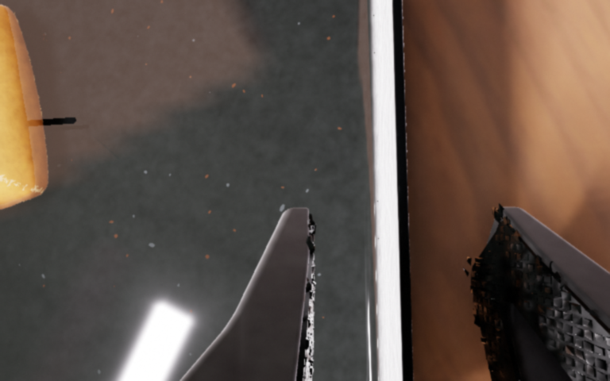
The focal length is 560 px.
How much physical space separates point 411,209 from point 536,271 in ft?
0.22

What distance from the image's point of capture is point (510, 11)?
0.14 meters

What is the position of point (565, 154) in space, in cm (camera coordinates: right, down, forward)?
(6.4, -0.9, 13.7)

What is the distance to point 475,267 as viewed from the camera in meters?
0.10

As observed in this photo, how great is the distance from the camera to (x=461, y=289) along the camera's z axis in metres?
0.14

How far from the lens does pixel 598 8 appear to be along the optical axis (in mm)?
140

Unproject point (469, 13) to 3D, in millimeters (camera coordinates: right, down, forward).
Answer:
(43, -47, 147)

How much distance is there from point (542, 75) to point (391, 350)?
81 mm

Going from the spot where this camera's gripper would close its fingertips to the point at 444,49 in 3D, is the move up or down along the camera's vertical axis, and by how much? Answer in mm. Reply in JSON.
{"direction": "up", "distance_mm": 45}

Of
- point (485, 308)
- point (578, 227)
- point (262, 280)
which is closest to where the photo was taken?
point (262, 280)

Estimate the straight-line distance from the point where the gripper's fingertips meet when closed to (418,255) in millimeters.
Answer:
45

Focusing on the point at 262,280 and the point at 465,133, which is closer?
the point at 262,280

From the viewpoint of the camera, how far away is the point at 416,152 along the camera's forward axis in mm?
144

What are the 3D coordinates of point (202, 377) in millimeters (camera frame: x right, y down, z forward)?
(-10, 18, 53)

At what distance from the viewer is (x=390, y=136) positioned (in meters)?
0.11

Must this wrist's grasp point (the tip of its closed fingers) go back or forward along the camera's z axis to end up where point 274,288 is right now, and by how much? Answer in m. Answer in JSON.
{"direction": "back", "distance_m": 0.031}

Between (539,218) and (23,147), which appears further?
(23,147)

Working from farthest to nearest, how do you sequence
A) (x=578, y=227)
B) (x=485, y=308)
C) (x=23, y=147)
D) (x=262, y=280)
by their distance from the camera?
(x=23, y=147) > (x=578, y=227) > (x=485, y=308) > (x=262, y=280)

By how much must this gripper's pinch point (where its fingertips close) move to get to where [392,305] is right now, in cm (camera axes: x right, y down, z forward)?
(0.1, 1.4, 0.6)

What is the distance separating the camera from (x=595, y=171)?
0.442 ft

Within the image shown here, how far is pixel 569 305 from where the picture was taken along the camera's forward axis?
6.8 cm

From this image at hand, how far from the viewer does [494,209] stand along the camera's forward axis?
92mm

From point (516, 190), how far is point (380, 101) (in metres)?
0.04

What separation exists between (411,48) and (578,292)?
0.314ft

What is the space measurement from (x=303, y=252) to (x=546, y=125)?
8.9 cm

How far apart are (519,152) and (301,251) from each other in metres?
0.08

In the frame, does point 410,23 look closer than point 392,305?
No
